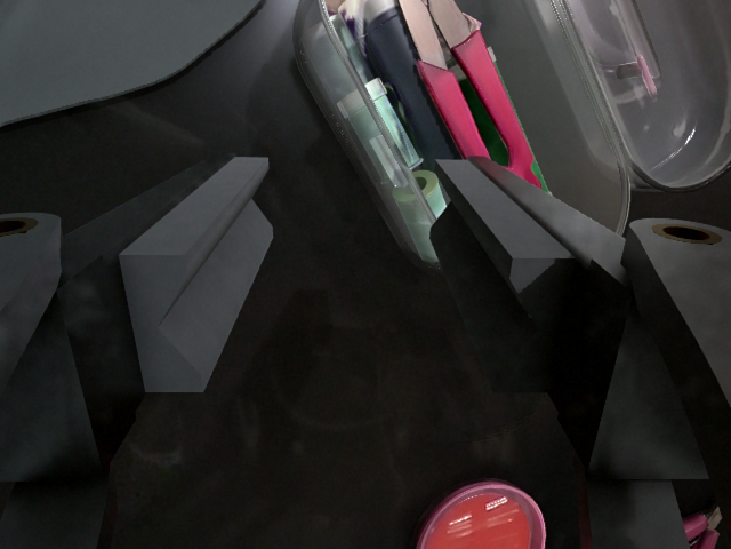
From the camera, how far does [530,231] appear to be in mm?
67

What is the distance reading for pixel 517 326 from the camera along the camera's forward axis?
0.217ft

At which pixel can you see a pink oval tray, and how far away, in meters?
(505, 485), 0.219 meters

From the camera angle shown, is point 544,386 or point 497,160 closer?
point 544,386

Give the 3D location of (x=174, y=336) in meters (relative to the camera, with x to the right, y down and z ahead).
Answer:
(-0.024, 0.008, 0.063)

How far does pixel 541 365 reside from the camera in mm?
64

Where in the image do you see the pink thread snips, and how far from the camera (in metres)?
(420, 22), 0.152 metres

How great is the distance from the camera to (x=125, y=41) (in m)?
0.156

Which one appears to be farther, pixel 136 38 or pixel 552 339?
pixel 136 38

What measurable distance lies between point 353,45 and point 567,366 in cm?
13.9

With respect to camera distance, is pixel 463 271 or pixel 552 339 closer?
pixel 552 339

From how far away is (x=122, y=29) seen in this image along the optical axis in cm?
15.4

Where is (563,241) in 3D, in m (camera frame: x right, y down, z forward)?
(0.025, -0.004, 0.062)

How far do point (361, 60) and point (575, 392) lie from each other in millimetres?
140

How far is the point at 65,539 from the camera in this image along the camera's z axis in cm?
4.7

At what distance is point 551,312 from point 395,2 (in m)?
0.126

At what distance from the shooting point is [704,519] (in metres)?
0.256

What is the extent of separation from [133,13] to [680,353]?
0.576ft

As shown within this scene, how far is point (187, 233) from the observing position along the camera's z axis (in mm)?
64
